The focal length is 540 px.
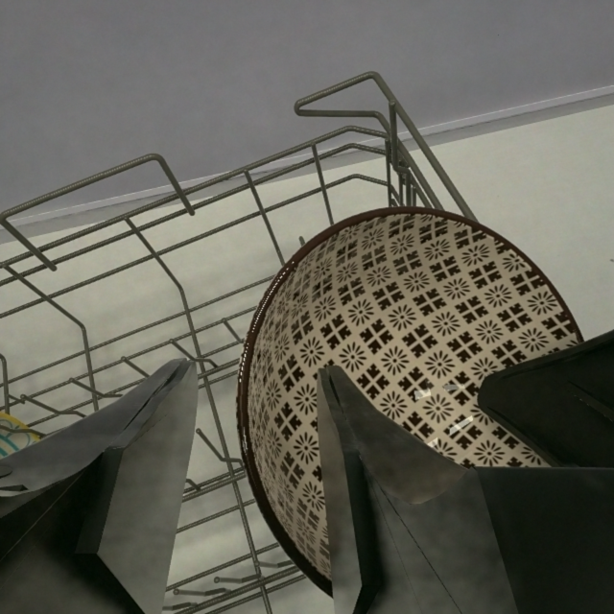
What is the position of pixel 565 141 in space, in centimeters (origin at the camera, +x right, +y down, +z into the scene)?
(29.2, -18.7, 61.4)

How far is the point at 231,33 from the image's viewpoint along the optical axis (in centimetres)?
51.4

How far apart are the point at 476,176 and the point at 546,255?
0.124 m

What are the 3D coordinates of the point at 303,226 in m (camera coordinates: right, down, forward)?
(-0.004, -0.091, 0.620)

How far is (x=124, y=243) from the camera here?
0.652m

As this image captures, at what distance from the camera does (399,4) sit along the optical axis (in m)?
0.510

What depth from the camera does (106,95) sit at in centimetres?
55.6

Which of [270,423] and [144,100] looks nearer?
[270,423]

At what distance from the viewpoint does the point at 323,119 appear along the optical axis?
0.622m

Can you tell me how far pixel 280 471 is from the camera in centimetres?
17.0

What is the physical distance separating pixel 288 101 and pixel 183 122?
118 mm

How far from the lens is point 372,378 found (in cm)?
20.5

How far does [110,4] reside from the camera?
47.5 cm

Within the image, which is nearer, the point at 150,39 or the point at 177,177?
the point at 150,39

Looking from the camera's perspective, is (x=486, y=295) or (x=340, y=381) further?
(x=486, y=295)

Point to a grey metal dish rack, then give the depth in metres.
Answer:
(396, 153), 0.391 metres

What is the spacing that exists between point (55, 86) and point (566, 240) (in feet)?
1.768

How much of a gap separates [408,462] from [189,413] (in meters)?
0.072
